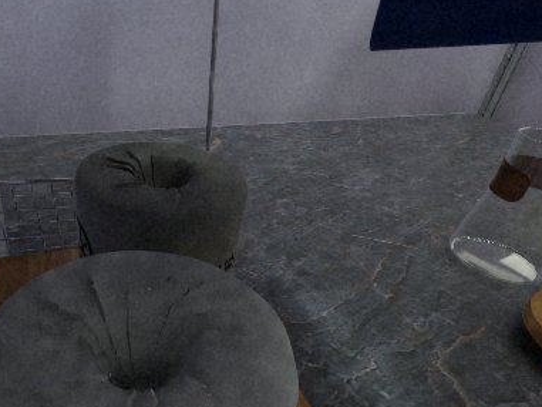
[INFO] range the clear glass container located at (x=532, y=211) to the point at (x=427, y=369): 19.5 cm.
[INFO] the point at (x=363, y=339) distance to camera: 33.3 cm.
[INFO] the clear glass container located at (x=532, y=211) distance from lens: 42.6 cm.
